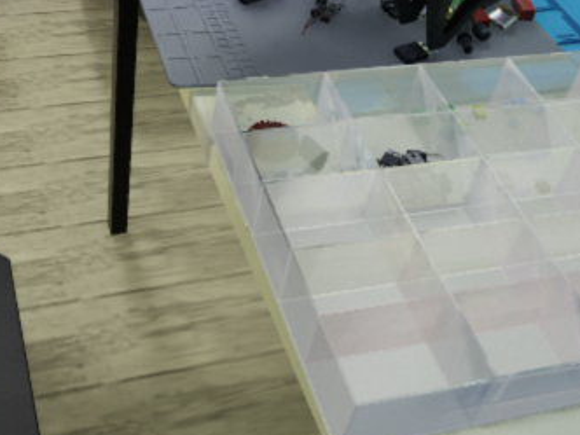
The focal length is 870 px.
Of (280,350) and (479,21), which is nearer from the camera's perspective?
(479,21)

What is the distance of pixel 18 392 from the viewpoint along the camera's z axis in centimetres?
105.7

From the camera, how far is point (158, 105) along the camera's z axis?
1852mm

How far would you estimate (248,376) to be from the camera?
4.674ft

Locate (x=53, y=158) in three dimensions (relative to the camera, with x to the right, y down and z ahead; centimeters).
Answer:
(-46.7, -11.7, 169.1)

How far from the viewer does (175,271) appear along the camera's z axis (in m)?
1.547

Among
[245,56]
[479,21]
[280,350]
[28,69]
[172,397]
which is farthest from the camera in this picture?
[28,69]

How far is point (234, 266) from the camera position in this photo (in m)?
1.579

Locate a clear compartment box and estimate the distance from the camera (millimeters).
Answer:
(444, 261), 492 millimeters

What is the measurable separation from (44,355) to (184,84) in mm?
918

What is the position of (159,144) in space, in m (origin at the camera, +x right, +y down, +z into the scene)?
(-0.266, -0.150, 1.770)

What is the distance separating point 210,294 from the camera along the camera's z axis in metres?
1.526

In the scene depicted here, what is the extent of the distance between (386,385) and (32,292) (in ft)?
3.697

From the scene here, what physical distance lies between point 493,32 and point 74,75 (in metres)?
1.354

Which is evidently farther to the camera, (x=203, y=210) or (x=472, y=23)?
(x=203, y=210)

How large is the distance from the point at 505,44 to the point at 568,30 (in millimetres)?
70

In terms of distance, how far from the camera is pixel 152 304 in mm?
1489

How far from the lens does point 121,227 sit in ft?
5.167
